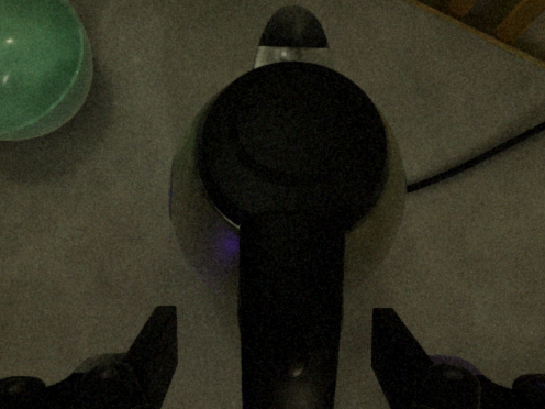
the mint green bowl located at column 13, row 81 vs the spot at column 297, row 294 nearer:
The spot at column 297, row 294
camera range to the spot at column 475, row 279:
381 mm
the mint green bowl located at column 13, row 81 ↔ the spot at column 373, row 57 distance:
368 mm
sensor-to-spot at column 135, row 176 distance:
391 mm
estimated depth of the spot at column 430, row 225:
388 mm
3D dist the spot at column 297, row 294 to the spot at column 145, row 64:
342 mm
